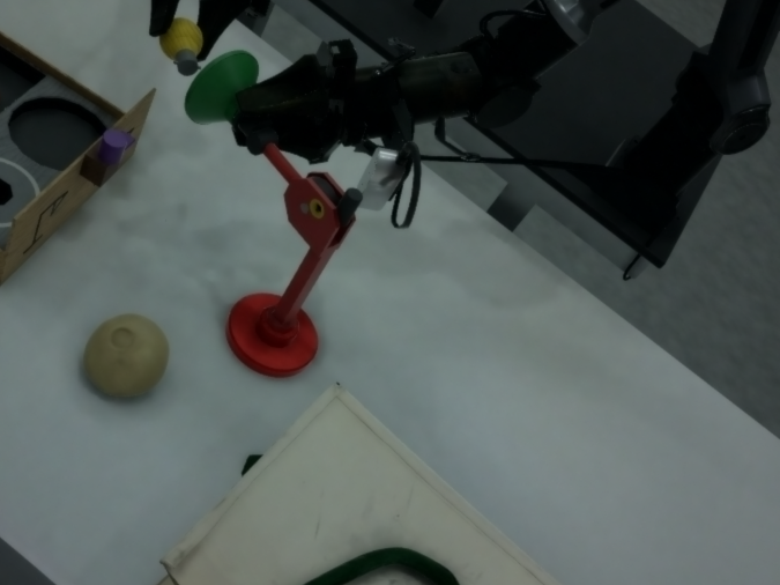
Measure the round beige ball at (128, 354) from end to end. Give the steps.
True span ≈ 7.0 cm
Edge pixels: (97, 386), (158, 325)
Span in pixels = √((158 − 97)² + (386 − 325)²) = 86 px
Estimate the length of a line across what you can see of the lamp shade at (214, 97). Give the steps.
True span ≈ 7.5 cm
Edge pixels: (199, 124), (242, 49)
Span in pixels = √((242 − 199)² + (124 − 49)²) = 86 px
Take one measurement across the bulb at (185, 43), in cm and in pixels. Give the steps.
True span ≈ 3.5 cm
Edge pixels: (170, 57), (200, 32)
Span in pixels = √((200 − 170)² + (57 − 32)²) = 39 px
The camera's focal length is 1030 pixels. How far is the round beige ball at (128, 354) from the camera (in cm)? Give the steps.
Depth = focal length × true span ÷ span in pixels = 1030 × 7.0 ÷ 86 = 83.8 cm
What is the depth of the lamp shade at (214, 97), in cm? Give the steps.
Depth = focal length × true span ÷ span in pixels = 1030 × 7.5 ÷ 86 = 89.8 cm
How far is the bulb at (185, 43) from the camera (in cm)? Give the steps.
Depth = focal length × true span ÷ span in pixels = 1030 × 3.5 ÷ 39 = 92.4 cm
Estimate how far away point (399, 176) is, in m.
0.846
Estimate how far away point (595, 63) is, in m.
1.333
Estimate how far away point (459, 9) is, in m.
1.278
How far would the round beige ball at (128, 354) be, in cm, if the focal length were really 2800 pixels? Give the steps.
Depth = focal length × true span ÷ span in pixels = 2800 × 7.0 ÷ 86 = 227.9 cm
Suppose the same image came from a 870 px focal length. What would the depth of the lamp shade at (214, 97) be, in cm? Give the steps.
Depth = focal length × true span ÷ span in pixels = 870 × 7.5 ÷ 86 = 75.9 cm
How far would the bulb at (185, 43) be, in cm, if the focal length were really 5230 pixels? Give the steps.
Depth = focal length × true span ÷ span in pixels = 5230 × 3.5 ÷ 39 = 469.4 cm
